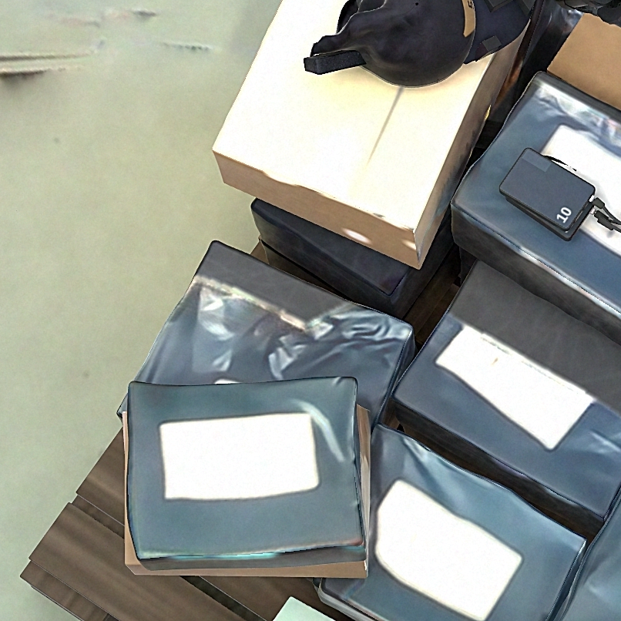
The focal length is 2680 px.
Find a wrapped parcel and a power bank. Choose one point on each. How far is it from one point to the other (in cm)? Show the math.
Wrapped parcel: pixel (298, 488), depth ≈ 352.6 cm
Power bank: pixel (553, 193), depth ≈ 358.6 cm
Offset across the image ≈ 51.7 cm
Depth offset = 358.6 - 352.6 = 6.0 cm
Distance = sqrt(offset across the image^2 + depth offset^2) = sqrt(51.7^2 + 6.0^2) = 52.0 cm
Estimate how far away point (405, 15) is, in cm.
348.3
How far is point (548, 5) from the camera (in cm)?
389.5
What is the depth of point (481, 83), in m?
3.645
